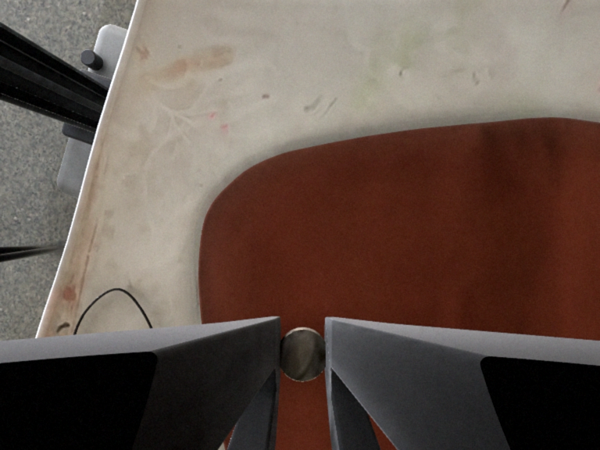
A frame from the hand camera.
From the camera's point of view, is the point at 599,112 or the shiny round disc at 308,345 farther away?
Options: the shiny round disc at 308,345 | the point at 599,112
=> the point at 599,112
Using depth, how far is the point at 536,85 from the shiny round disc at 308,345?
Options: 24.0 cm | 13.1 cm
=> 13.1 cm
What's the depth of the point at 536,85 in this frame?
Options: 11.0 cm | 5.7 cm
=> 11.0 cm
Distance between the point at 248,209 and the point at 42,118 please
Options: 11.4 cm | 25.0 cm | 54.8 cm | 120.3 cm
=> 120.3 cm
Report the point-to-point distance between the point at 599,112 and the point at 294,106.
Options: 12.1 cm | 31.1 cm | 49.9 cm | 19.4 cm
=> 12.1 cm
